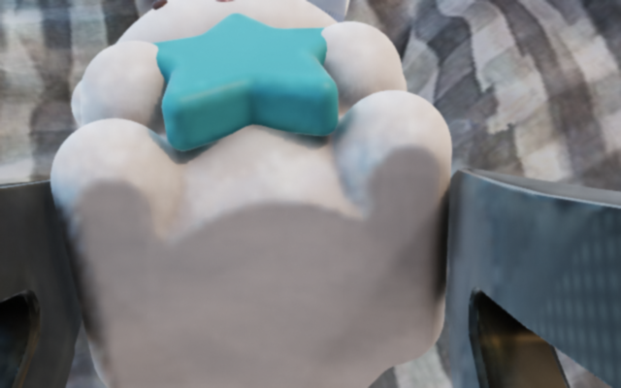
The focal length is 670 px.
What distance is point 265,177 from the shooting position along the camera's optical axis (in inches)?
2.56

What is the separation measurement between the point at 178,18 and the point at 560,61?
0.348 ft

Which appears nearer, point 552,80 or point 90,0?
point 552,80

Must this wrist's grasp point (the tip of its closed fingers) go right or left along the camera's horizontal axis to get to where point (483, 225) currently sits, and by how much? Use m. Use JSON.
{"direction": "right", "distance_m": 0.020}

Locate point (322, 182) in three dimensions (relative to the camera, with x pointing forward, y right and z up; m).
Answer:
(0.066, 0.001, 0.001)

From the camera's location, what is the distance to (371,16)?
20.8 cm

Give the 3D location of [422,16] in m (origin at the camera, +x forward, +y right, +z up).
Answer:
(0.197, 0.033, 0.052)

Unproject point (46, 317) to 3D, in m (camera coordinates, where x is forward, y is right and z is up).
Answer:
(0.064, -0.025, -0.012)

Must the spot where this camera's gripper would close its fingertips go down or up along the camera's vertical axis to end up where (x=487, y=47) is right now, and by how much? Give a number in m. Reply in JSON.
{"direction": "up", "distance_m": 0.041}

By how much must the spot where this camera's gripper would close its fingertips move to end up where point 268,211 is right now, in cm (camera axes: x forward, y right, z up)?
(-1.0, 0.1, 0.2)

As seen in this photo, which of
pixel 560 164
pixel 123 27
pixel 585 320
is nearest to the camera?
pixel 585 320

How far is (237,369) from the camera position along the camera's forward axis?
76 mm

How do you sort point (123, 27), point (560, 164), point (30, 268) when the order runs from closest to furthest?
point (30, 268) → point (560, 164) → point (123, 27)

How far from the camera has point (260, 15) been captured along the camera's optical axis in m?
0.090

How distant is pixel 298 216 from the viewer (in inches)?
2.60

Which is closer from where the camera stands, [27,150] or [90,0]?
[27,150]

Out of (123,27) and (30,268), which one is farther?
(123,27)

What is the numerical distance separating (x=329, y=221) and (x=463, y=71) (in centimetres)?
12.1

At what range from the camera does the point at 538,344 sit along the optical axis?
2.41 inches

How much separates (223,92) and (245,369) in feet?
0.105

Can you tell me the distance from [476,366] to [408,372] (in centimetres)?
8.8

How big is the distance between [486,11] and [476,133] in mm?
35

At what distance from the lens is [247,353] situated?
7.5cm

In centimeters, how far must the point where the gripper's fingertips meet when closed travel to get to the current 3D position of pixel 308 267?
0.8

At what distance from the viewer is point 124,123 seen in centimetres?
6.4

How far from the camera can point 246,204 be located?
0.064 m

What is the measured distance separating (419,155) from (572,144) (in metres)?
0.102
